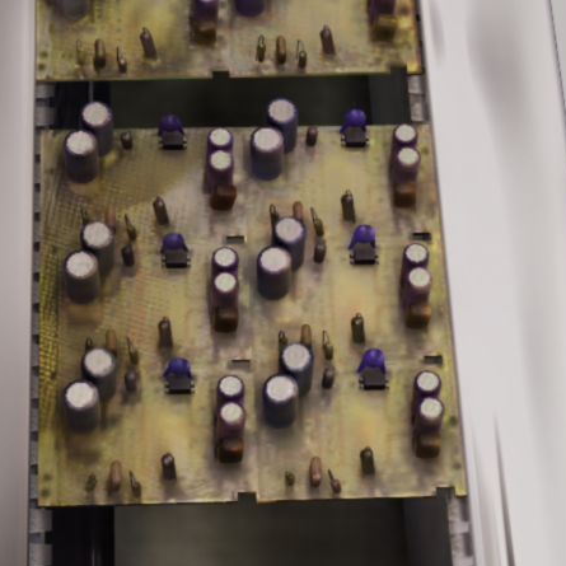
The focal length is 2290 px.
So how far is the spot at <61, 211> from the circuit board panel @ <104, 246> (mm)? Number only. 37
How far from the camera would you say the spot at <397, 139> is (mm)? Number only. 826
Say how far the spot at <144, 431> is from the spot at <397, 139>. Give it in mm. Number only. 142
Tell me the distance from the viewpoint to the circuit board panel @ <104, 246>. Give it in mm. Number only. 797
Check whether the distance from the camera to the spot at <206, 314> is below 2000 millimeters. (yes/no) Yes
